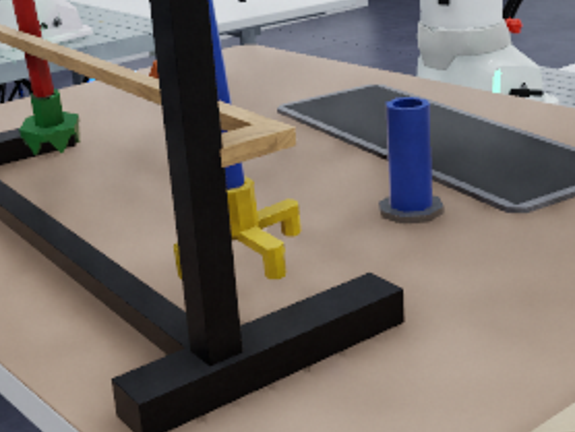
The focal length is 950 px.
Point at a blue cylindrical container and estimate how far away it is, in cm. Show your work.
Location: (412, 178)
Edges: (411, 97), (411, 223)
Span in pixels = 223 - 97 = 126 px
True span ≈ 9.2 cm
Distance = focal length · true span / span in pixels = 950 · 9.2 / 126 = 69.4 cm
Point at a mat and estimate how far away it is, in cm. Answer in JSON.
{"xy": [478, 143], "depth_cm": 83.0}
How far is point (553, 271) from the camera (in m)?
0.60
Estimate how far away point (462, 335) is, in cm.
53.8
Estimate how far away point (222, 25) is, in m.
2.32
